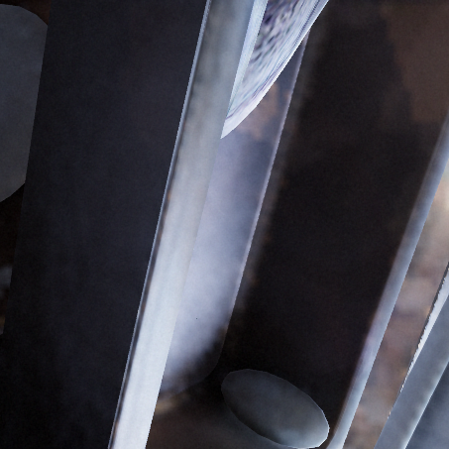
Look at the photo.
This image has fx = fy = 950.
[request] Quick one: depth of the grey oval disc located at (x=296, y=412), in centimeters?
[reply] approx. 52.6 cm
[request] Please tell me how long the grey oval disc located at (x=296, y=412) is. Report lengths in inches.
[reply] approx. 2.7 in
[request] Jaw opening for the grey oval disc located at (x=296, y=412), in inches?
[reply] approx. 1.3 in
